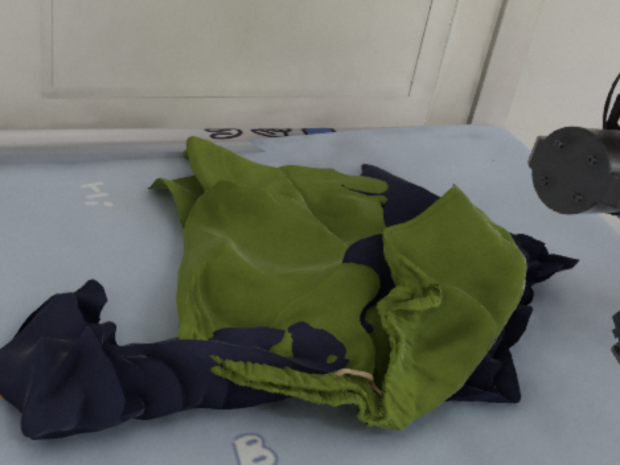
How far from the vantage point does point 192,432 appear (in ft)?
2.319

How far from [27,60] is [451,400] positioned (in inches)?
24.36

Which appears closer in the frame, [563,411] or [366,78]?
[563,411]

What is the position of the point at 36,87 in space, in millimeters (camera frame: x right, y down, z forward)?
(-323, -171, 1046)

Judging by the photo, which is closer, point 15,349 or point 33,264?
point 15,349

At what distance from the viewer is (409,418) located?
28.89 inches

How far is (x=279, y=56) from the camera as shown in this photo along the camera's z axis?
3.736 ft

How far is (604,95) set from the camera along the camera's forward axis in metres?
1.498

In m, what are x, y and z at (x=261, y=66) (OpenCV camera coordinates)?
(-0.063, -0.212, 1.138)

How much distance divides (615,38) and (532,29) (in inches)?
10.00

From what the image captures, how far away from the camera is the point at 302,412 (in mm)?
747

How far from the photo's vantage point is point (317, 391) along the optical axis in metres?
0.702

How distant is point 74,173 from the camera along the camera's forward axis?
100.3 centimetres

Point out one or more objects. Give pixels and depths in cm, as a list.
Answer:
- green garment (442,300): 76.9 cm
- dark blue garment (54,395): 65.8 cm

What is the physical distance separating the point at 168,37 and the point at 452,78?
420mm

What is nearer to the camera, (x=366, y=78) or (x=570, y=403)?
(x=570, y=403)

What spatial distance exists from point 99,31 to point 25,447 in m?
0.545

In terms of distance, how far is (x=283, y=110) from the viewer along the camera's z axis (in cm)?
118.5
